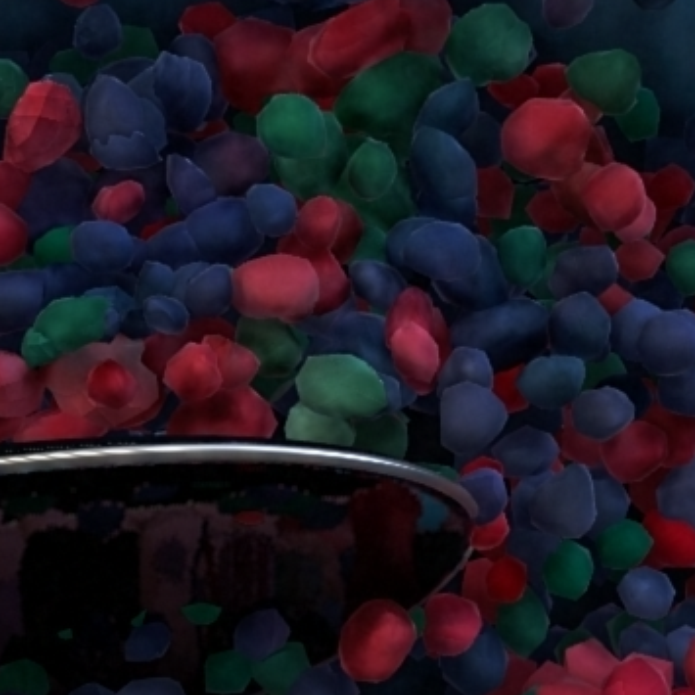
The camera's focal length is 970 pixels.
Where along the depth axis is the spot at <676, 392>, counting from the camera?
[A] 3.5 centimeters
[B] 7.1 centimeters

[B] 7.1 centimeters

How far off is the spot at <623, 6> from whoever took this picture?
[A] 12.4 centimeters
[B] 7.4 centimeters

[B] 7.4 centimeters

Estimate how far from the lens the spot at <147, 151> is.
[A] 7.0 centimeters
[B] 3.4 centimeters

[A] 7.0 centimeters

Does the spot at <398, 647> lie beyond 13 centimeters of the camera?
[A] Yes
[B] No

[B] No

